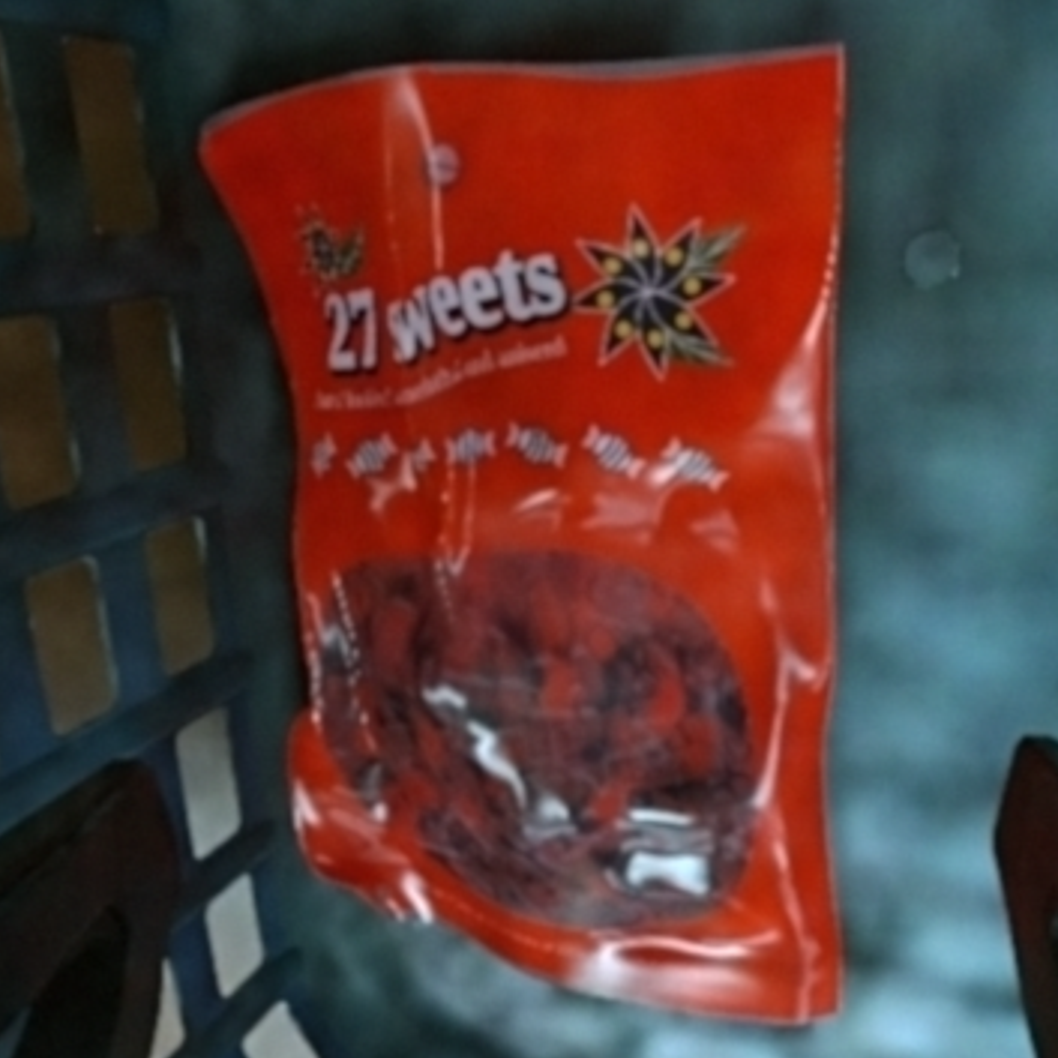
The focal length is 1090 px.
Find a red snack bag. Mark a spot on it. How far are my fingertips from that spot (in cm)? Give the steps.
Where the fingertips would meet: pixel (588, 817), depth ≈ 10.0 cm
Red snack bag: pixel (600, 657), depth ≈ 17.4 cm
Ahead = object depth - fingertip depth = 17.4 - 10.0 = 7.4 cm
Right of the fingertips ≈ 0.2 cm
Down from the fingertips ≈ -1.1 cm
Total distance = √(ahead² + right² + down²) = √(7.4² + 0.2² + (-1.1)²) = 7.5 cm
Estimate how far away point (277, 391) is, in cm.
19.1
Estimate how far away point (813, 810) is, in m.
0.184
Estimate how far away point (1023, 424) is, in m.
0.159
